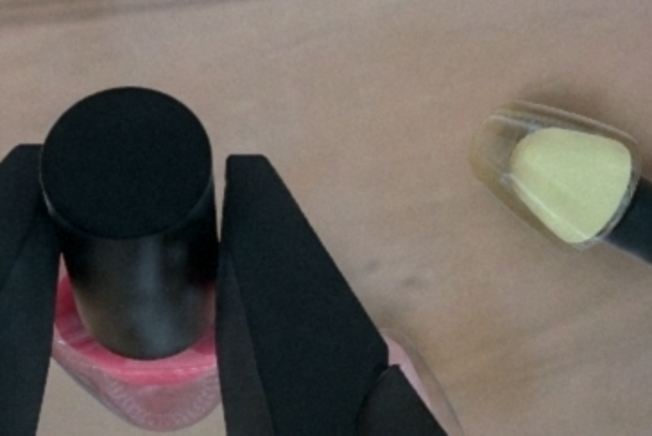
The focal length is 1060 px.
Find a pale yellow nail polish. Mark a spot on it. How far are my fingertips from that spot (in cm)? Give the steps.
Where the fingertips would meet: pixel (143, 188), depth: about 11.2 cm
Pale yellow nail polish: pixel (584, 178), depth: about 20.2 cm
Forward = object depth - fingertip depth = 20.2 - 11.2 = 9.0 cm
Right of the fingertips: about 7.8 cm
Down from the fingertips: about 0.5 cm
Total distance = sqrt(forward^2 + right^2 + down^2) = sqrt(9.0^2 + 7.8^2 + 0.5^2) = 11.9 cm
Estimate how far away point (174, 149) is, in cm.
9.2
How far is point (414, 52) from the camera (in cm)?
20.2
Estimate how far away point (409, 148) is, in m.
0.207
